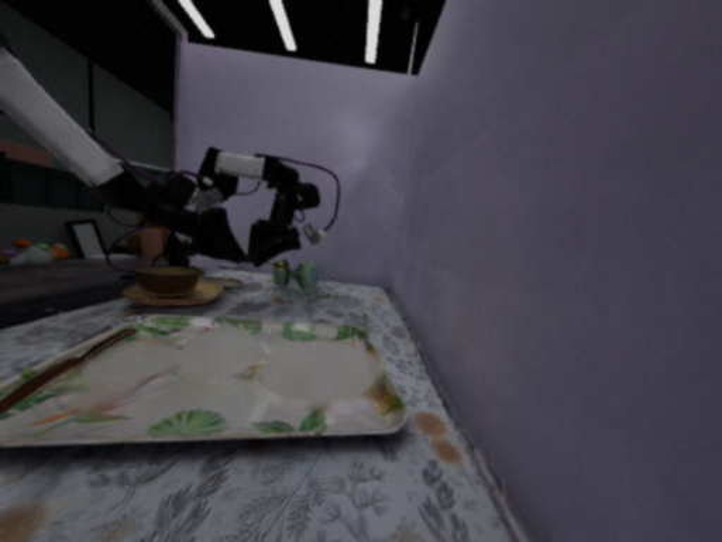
The distance from the camera to the brown utensil at (x=10, y=400) comes out to 10.0 in.
From the viewpoint of this photo, the point at (x=411, y=490) is 8.8 in away.
Comparing how far the cream leaf patterned tray at (x=98, y=395) and the green headphones at (x=309, y=280) are from the camera, the nearer is the cream leaf patterned tray.
The distance from the camera to the bowl at (x=164, y=285) comes out to 21.7 in.
Of the point at (x=51, y=105) and the yellow plate at (x=212, y=290), the more distant from the viewpoint is the yellow plate at (x=212, y=290).
From the lens, the point at (x=261, y=259) is about 24.8 in away.
